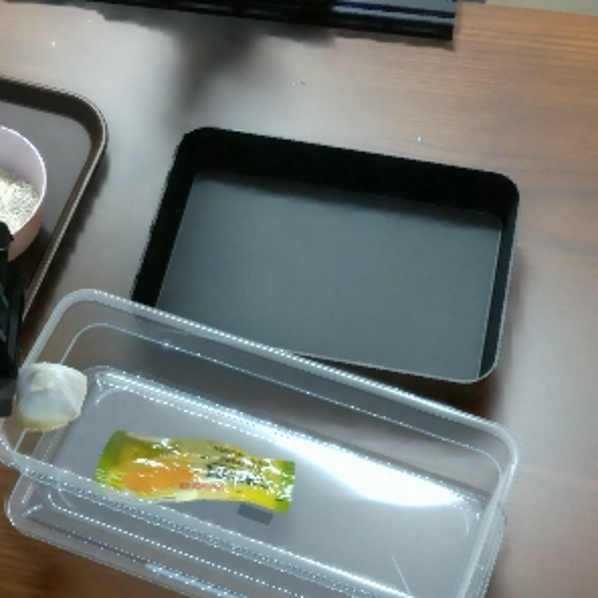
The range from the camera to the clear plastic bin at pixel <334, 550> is 85 centimetres.
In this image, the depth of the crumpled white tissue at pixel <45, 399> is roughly 75 centimetres.
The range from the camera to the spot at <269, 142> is 99 centimetres.
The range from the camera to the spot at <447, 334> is 94 centimetres.
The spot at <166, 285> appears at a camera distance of 96 centimetres.
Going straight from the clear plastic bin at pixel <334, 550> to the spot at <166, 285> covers 25 centimetres.
